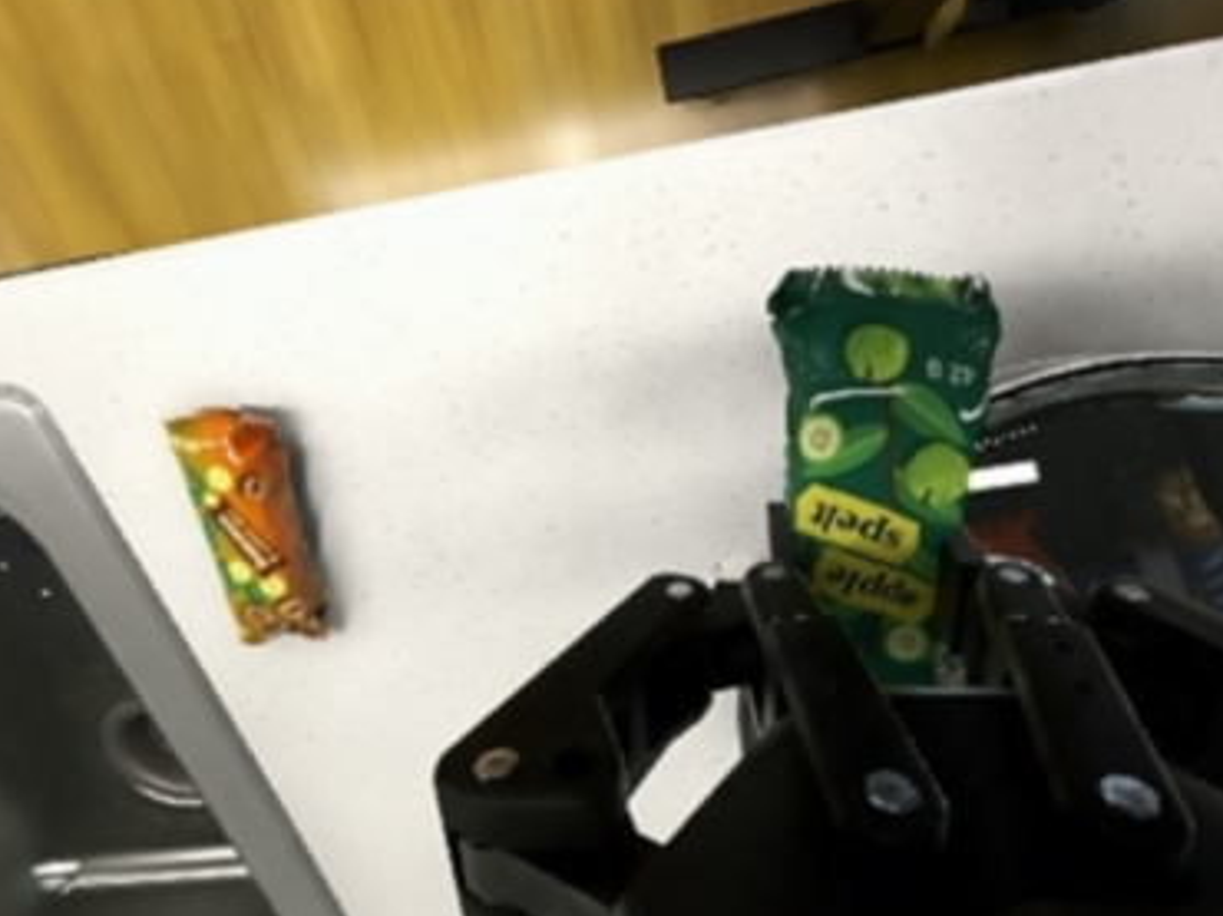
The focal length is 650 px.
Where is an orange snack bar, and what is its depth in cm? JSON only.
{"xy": [259, 497], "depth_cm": 27.7}
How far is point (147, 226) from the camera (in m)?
1.08
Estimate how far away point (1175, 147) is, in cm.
23.4
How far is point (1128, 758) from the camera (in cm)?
7.4
